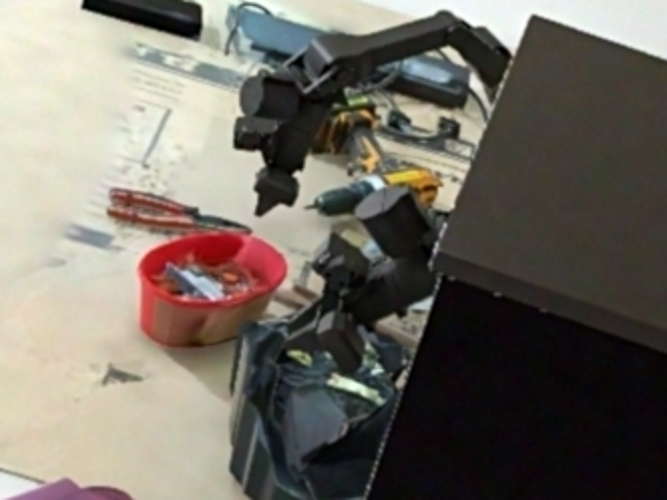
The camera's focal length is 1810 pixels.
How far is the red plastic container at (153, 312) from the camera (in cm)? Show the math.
Physical span ≈ 18.2 cm
Edges: (140, 293), (276, 288)
Apparent span = √((276 - 140)² + (293 - 288)²) = 136 px
Distance from the camera = focal length · physical span / apparent span = 1810 · 18.2 / 136 = 242.2 cm
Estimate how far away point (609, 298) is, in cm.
133.6
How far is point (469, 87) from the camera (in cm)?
316.0
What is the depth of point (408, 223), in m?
1.95
